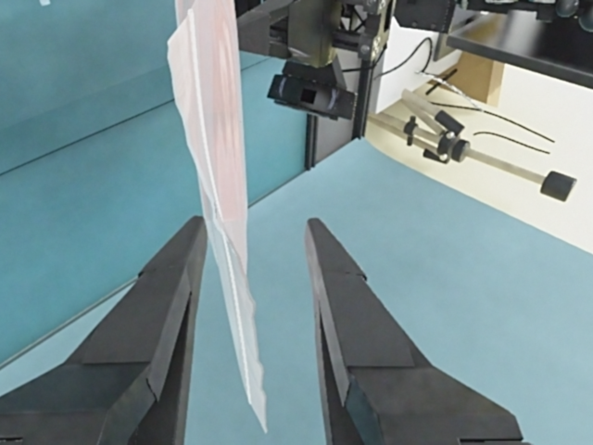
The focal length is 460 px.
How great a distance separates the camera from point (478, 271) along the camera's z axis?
700 millimetres

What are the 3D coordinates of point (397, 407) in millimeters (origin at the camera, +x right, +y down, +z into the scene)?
(17, 32, 80)

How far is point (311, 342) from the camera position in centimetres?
59.8

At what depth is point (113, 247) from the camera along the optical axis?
0.581m

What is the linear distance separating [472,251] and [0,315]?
652mm

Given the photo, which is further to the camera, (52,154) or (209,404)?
(209,404)

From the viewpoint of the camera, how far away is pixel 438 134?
39.30 inches

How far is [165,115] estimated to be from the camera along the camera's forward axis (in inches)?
21.45

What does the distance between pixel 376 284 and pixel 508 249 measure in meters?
0.231

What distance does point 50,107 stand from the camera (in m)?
0.435

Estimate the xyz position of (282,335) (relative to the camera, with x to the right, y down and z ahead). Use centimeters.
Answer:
(-1.9, 14.9, 60.5)

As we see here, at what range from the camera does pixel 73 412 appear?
75 mm

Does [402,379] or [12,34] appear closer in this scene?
[402,379]

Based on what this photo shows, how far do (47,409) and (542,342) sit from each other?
658 millimetres

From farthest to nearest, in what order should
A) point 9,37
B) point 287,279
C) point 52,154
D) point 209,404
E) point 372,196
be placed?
point 372,196, point 287,279, point 209,404, point 52,154, point 9,37

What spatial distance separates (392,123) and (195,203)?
1.907 ft

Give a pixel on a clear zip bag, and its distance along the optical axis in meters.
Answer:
(201, 51), 0.094 meters

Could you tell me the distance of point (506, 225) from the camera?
0.779m
